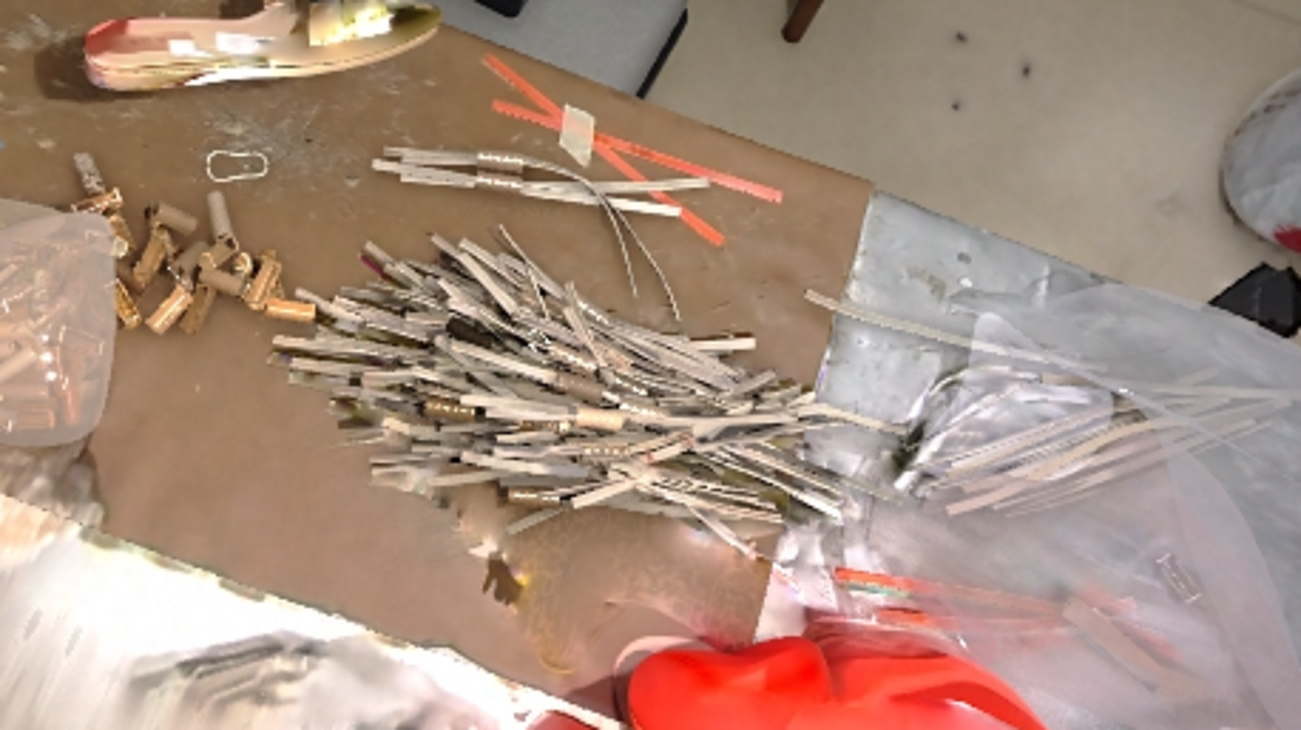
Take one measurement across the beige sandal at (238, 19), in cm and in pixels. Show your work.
True size ≈ 24.2 cm
Edge pixels: (88, 33), (431, 3)
Size in pixels = sqrt((431 - 88)^2 + (33 - 3)^2) = 344 px
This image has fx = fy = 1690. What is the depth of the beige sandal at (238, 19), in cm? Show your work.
Distance from the camera = focal length * true size / size in pixels = 1690 * 24.2 / 344 = 118.9 cm
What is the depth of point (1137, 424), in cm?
122.9
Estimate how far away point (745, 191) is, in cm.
128.6
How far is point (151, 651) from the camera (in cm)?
110.7
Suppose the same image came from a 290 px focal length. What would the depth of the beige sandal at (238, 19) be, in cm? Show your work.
Distance from the camera = focal length * true size / size in pixels = 290 * 24.2 / 344 = 20.4 cm
